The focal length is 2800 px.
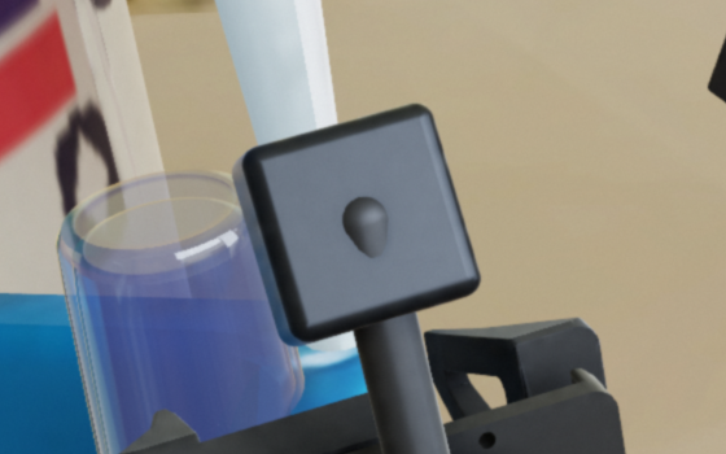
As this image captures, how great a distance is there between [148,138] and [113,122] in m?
0.06

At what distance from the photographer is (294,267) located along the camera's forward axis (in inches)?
22.51

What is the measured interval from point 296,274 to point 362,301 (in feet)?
0.05

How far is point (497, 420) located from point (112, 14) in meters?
0.58

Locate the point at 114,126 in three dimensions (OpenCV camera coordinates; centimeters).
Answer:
(-10.2, -4.1, 115.2)

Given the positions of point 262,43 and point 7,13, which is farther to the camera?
point 7,13

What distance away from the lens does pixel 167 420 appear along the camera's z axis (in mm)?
671

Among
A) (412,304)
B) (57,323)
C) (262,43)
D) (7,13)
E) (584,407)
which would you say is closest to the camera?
(412,304)

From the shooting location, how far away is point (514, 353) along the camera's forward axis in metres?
0.64

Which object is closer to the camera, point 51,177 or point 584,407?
point 584,407

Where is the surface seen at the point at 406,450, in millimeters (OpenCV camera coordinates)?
(9, 47, 584)

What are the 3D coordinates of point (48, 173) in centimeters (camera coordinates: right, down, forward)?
(-12.3, -2.1, 109.6)

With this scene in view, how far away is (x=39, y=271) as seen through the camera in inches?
43.07

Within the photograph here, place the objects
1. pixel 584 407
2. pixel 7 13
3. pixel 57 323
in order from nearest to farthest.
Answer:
1. pixel 584 407
2. pixel 57 323
3. pixel 7 13

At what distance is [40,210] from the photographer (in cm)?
109.2

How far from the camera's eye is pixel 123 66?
1174mm

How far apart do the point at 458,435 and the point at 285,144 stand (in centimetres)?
8.1

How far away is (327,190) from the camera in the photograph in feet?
1.89

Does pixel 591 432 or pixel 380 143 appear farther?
pixel 591 432

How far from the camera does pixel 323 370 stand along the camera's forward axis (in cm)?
85.5

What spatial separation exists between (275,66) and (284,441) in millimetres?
217

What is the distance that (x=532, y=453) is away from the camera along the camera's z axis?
0.62m

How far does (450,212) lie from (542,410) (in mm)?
61
